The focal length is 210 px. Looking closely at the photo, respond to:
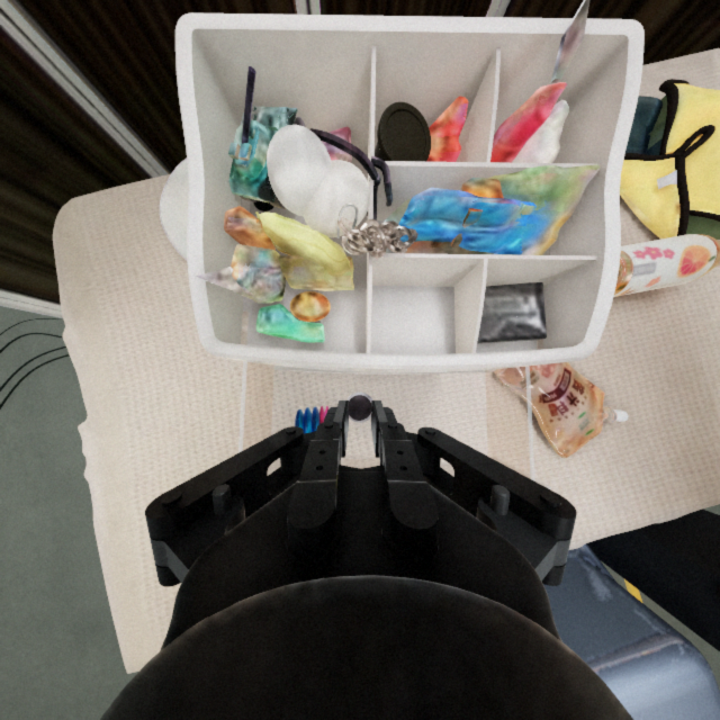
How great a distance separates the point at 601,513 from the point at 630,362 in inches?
8.99

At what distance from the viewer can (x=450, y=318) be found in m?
0.140

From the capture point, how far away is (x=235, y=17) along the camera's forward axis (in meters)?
0.095

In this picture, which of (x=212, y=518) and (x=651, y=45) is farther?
(x=651, y=45)

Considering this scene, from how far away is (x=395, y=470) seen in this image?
0.072 metres

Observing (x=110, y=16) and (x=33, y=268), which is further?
(x=33, y=268)

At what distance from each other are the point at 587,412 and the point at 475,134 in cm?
37.6

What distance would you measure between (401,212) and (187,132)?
11.1 centimetres

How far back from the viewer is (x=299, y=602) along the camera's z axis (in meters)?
0.023

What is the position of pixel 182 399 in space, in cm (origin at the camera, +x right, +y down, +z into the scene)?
(-26.8, 6.0, 32.4)

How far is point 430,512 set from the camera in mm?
54

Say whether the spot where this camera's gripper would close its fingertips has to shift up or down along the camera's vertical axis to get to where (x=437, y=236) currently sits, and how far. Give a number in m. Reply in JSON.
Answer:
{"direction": "up", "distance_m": 0.113}

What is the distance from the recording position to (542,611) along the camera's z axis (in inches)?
1.67

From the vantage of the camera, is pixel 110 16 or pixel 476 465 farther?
pixel 110 16

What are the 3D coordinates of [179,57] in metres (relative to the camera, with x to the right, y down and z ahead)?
(-0.080, -0.135, 0.095)

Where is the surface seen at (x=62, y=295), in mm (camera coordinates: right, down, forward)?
(-467, -101, 336)

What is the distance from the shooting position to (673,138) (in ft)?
1.048

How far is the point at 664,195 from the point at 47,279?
1195 millimetres

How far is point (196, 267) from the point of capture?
10.4 centimetres

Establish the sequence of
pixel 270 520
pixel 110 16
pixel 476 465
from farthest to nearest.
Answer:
pixel 110 16 → pixel 476 465 → pixel 270 520

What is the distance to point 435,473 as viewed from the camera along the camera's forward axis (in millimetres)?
105

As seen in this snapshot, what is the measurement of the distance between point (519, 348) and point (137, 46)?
0.818 metres

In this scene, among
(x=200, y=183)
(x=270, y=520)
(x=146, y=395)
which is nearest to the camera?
(x=270, y=520)

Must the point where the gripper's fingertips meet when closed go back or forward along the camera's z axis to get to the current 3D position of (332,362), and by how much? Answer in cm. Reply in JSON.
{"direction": "back", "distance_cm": 3.6}

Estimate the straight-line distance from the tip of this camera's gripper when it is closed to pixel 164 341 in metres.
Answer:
0.359

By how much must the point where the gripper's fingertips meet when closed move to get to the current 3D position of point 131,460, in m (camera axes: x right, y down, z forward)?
(-0.338, 0.108, 0.165)

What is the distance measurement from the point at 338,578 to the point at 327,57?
0.190m
